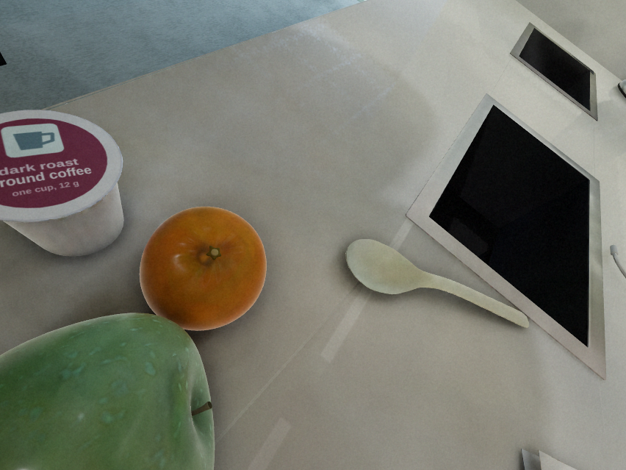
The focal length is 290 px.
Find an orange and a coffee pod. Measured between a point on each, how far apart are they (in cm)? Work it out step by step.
Orange: at (213, 262), depth ~ 10.9 cm
Coffee pod: at (59, 196), depth ~ 9.9 cm
Difference across the image ~ 5.5 cm
Depth difference = 10.9 - 9.9 = 1.0 cm
Distance = sqrt(difference across the image**2 + depth difference**2) = sqrt(5.5**2 + 1.0**2) = 5.6 cm
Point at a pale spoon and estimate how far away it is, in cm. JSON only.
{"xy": [380, 276], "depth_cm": 18.3}
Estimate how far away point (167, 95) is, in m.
0.195
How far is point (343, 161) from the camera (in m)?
0.224
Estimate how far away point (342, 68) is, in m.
0.287
